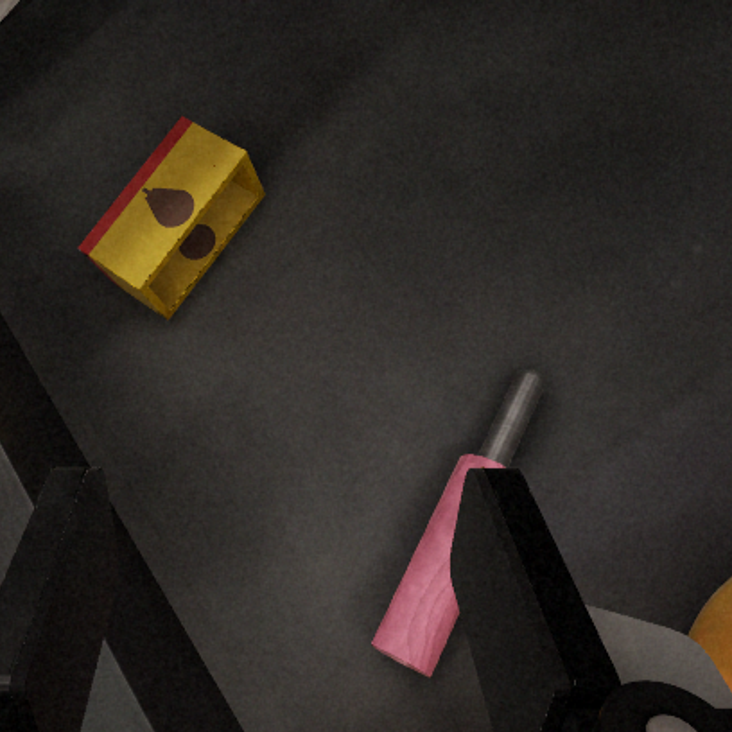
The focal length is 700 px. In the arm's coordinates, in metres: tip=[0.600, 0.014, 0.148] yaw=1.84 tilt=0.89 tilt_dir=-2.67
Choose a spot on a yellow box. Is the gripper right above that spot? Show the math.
Yellow box: pixel (162, 219)
Where the gripper would land: (384, 571)
Offset right in the image ~ -0.085 m
Offset up in the image ~ 0.144 m
Image right, in the arm's axes = (cos(yaw), sin(yaw)) = (cos(1.84), sin(1.84)) = (-0.266, 0.964)
Image up, in the arm's axes = (-sin(yaw), cos(yaw)) = (-0.964, -0.266)
Move = offset right * image right + offset up * image up = -0.085 * (-0.266, 0.964) + 0.144 * (-0.964, -0.266) = (-0.116, -0.120) m
Target = tip + move = (0.600, 0.014) + (-0.116, -0.120) = (0.484, -0.106) m
Distance to move = sqrt((-0.116)**2 + (-0.120)**2) = 0.167 m
Lined up (within 0.02 m)? 0.167 >= 0.02, so no
